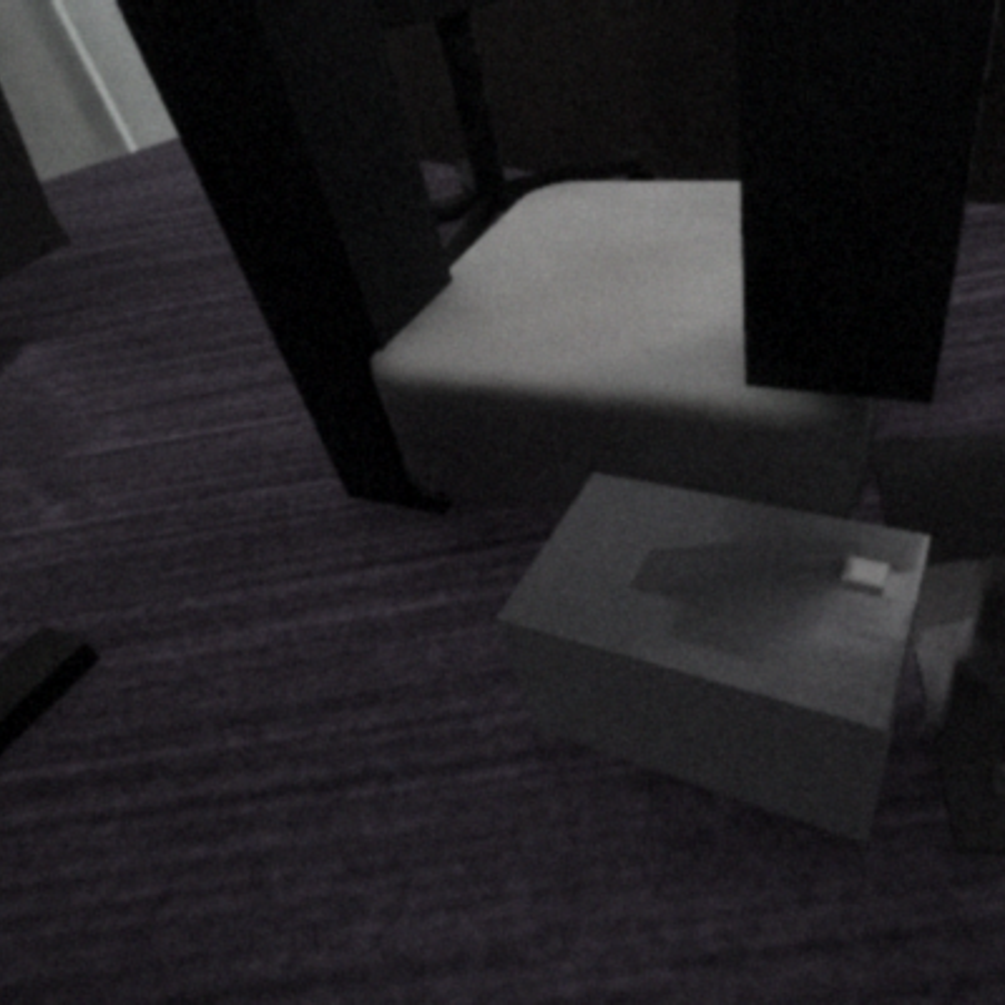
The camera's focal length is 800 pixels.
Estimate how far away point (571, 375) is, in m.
0.70
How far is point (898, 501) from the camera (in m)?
0.82
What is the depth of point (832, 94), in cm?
48.0
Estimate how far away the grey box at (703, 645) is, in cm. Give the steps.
Real size ≈ 28.2 cm
Opposite edges: (507, 602), (901, 690)
Size in pixels = √((901 − 507)² + (690 − 602)²) = 404 px
Depth = focal length × real size / size in pixels = 800 × 28.2 / 404 = 55.8 cm
